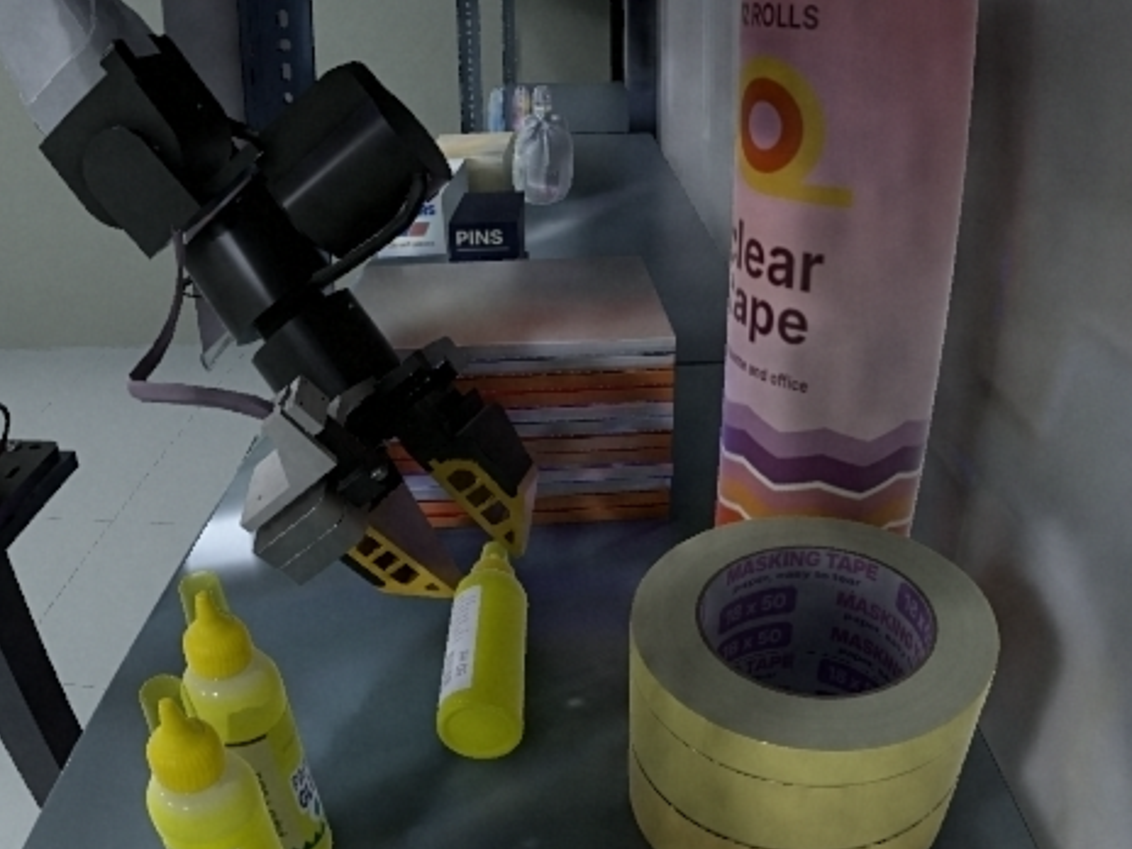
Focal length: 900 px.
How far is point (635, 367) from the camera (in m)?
0.458
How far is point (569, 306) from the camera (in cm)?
50.3
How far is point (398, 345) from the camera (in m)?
0.451
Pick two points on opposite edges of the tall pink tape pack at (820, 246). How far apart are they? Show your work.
Physical size ≈ 8.9 cm
Edges: (732, 243), (956, 253)
Apparent size = √((956 − 732)² + (253 − 243)²) = 224 px
